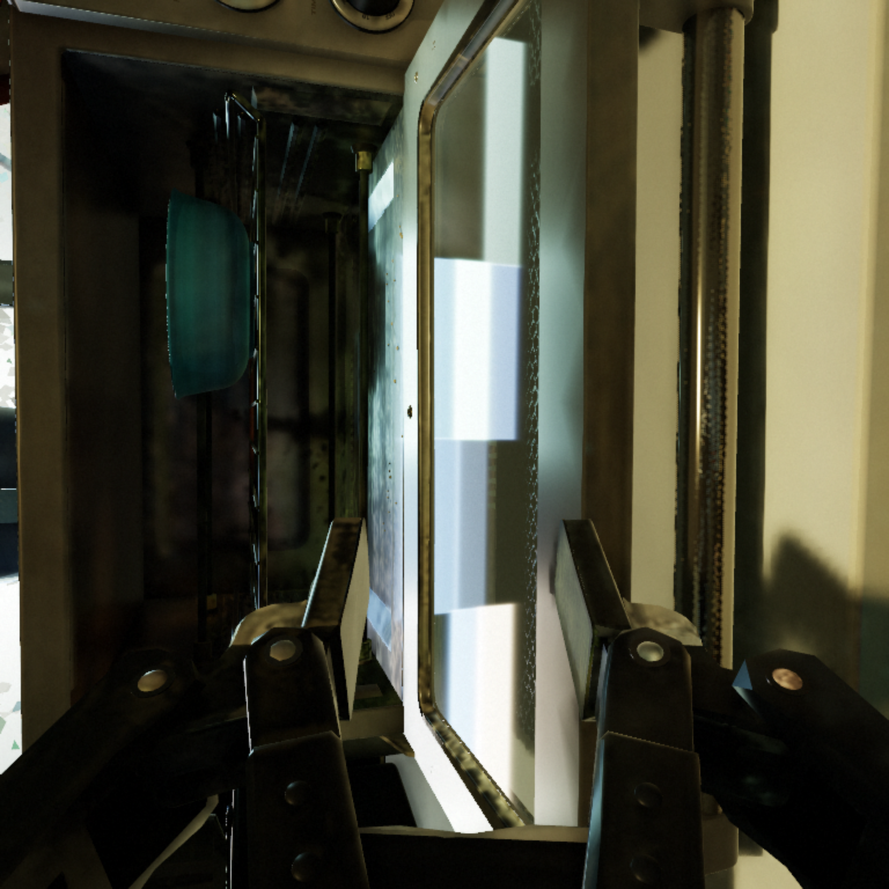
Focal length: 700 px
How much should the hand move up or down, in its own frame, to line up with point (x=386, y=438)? The up/down move of the end effector in its own frame that lines it up with point (x=386, y=438) is 98 millimeters down.
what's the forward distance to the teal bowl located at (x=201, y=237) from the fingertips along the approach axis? Close to 237 millimeters.
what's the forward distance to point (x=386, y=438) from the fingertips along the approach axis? Close to 270 millimeters.
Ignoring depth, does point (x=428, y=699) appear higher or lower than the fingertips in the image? In the image, point (x=428, y=699) appears lower than the fingertips.
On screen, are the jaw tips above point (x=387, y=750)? Yes.
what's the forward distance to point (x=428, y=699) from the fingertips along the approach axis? Close to 127 millimeters.
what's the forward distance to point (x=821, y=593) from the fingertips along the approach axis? Close to 29 millimeters.
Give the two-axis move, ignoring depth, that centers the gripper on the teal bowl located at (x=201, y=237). Needs 127 millimeters to the left and 31 millimeters up to point at the teal bowl located at (x=201, y=237).
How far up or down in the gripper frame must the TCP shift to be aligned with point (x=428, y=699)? About 173 millimeters down.
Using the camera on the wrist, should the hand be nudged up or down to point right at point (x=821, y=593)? Direction: down.
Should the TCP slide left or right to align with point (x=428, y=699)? Confirmed: left.
